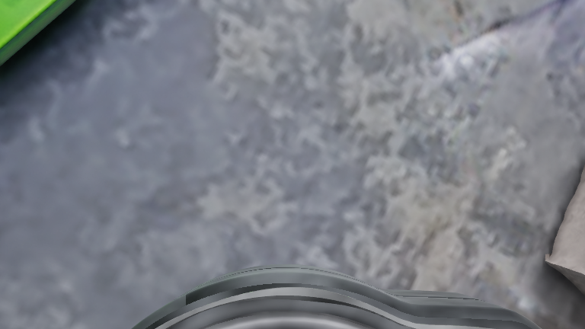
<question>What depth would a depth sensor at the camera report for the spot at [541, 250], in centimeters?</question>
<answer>26.2cm.</answer>
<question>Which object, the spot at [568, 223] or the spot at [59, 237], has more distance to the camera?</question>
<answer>The spot at [568, 223].</answer>
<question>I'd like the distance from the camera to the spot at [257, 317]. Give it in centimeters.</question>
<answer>7.6cm.</answer>
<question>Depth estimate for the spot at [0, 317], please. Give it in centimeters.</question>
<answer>21.1cm.</answer>
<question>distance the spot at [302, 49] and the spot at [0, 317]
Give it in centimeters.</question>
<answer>14.7cm.</answer>
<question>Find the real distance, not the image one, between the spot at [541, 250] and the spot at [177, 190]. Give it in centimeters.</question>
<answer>16.0cm.</answer>
